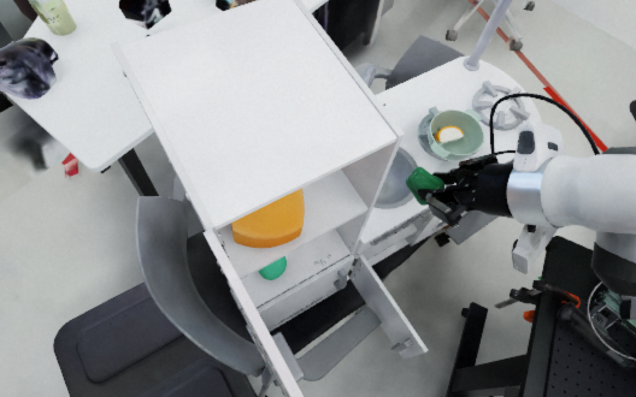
Input: What depth does the camera see the green vegetable at pixel (414, 178) at in cm? Round it. Answer in JSON.
Output: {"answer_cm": 68}
Input: The point at (13, 298) — depth in cm? Round it. Answer in JSON.
Output: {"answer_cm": 162}
Input: Which one is less deep in the scene, the light green pan at pixel (467, 119) or the spray bottle at pixel (47, 10)? Answer in JSON.
Output: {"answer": "light green pan"}
